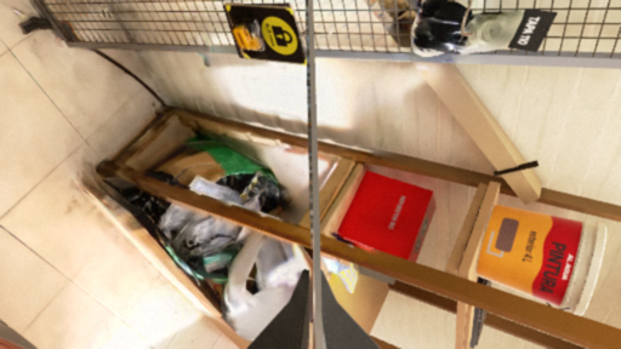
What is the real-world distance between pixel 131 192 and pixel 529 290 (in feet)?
3.534

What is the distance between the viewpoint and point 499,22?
2.254 feet

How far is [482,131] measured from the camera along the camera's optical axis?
94.3 cm

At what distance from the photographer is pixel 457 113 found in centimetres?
93.1

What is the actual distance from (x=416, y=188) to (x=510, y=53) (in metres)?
0.506

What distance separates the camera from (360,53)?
34.07 inches

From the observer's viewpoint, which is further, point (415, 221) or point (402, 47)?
point (415, 221)

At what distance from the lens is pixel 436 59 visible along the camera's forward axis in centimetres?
81.0

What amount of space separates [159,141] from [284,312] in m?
1.417

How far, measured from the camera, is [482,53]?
2.525 feet

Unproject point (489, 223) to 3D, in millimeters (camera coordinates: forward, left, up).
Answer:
(970, -398, -109)

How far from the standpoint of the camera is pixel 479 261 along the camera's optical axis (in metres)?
0.975

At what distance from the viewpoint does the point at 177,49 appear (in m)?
1.061

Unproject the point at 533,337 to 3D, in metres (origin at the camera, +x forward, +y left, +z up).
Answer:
(1.541, -0.787, -0.577)

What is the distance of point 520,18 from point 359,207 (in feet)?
2.130

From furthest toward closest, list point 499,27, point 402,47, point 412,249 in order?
1. point 412,249
2. point 402,47
3. point 499,27

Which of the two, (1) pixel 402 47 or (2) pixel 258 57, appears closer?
(1) pixel 402 47
